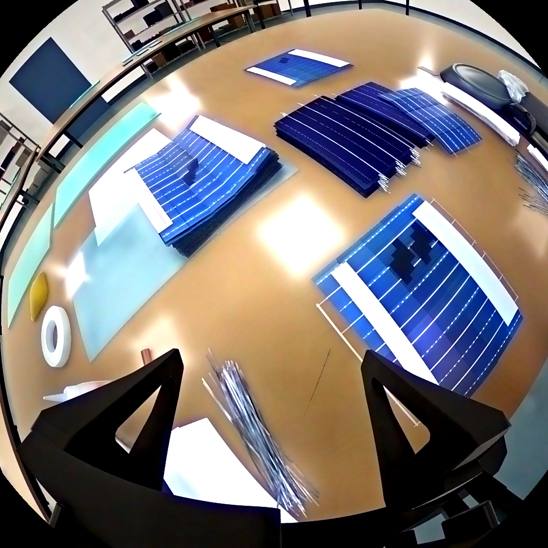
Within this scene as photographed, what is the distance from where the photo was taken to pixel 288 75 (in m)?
0.375

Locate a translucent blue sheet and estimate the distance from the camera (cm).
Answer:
(123,261), 30.8 cm

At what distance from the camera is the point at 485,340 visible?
16.9 centimetres

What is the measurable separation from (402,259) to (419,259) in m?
0.020

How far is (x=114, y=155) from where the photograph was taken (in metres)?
0.438

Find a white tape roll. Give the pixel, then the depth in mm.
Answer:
[47,335], 303 mm

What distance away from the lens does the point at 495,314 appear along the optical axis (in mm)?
172

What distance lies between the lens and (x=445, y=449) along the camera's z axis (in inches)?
1.61

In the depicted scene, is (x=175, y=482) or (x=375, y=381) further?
(x=175, y=482)

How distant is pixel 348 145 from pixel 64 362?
0.586 metres

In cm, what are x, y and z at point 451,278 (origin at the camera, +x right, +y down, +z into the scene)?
(19.2, 0.4, 19.9)

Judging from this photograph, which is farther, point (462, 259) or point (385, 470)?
point (462, 259)

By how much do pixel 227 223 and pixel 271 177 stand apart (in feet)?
0.271

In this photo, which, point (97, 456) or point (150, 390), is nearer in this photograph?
point (97, 456)

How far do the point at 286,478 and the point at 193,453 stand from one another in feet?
0.352

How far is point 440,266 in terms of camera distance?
206 mm

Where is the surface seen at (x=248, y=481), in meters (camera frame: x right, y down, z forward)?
(-0.027, 0.221, 0.177)

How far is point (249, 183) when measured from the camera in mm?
275

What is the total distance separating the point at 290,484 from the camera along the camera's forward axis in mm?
173

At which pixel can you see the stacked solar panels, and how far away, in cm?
(203, 185), 28.7 cm

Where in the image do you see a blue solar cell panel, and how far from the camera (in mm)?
[380,257], 225 mm
